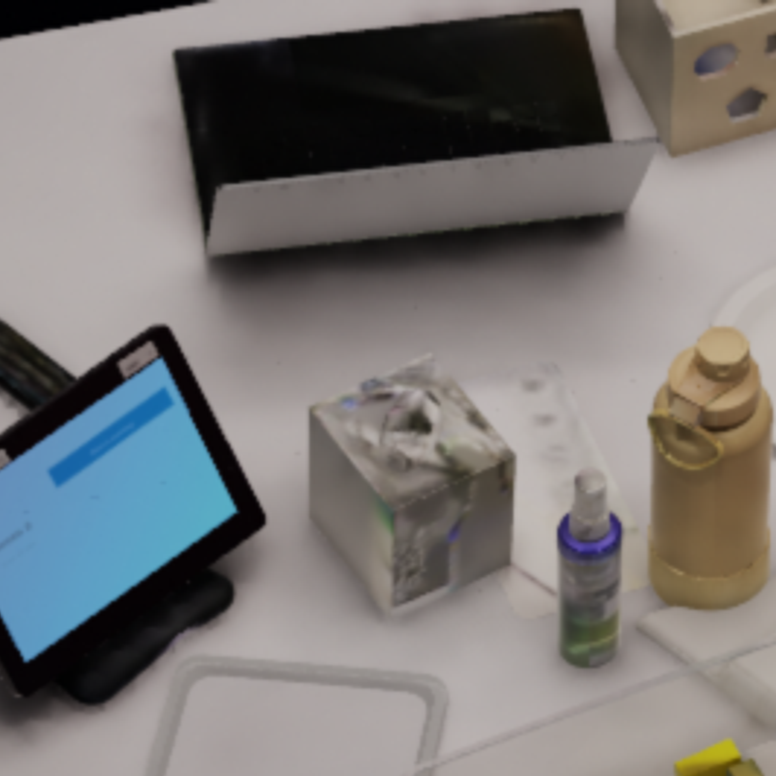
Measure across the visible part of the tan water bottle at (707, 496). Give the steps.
True span ~ 9.0 cm
Edge pixels: (651, 495), (770, 498)
Apparent span = sqrt((770 - 651)**2 + (498 - 495)**2) = 119 px
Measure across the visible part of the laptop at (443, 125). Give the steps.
True span ~ 34.7 cm
Edge pixels: (190, 152), (606, 108)
Apparent span = sqrt((606 - 190)**2 + (152 - 108)**2) = 418 px
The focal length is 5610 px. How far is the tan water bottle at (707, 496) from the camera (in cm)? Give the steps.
Distance from the camera = focal length * true span / apparent span = 5610 * 9.0 / 119 = 424.3 cm
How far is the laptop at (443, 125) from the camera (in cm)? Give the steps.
Distance from the camera = focal length * true span / apparent span = 5610 * 34.7 / 418 = 465.7 cm
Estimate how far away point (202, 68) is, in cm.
468.5
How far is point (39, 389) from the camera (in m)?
4.449
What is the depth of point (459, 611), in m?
4.329
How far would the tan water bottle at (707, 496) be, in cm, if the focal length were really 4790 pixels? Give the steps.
Distance from the camera = focal length * true span / apparent span = 4790 * 9.0 / 119 = 362.3 cm
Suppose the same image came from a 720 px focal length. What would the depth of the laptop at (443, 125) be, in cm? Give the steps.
Distance from the camera = focal length * true span / apparent span = 720 * 34.7 / 418 = 59.8 cm
